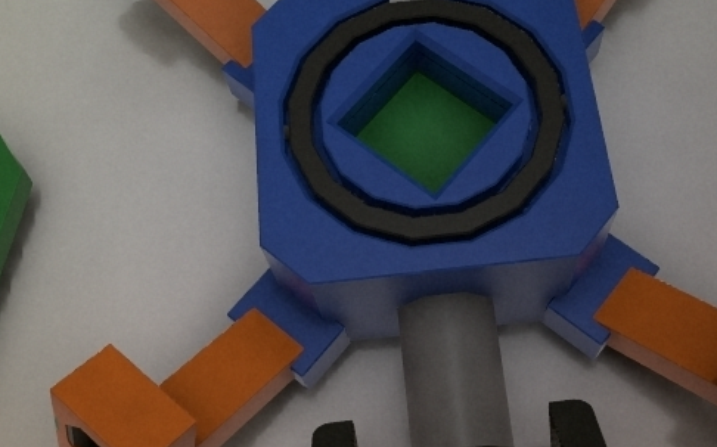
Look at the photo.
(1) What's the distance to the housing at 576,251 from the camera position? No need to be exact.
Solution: 7 inches
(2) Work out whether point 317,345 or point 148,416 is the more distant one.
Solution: Point 317,345
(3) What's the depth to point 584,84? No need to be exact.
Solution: 8 inches
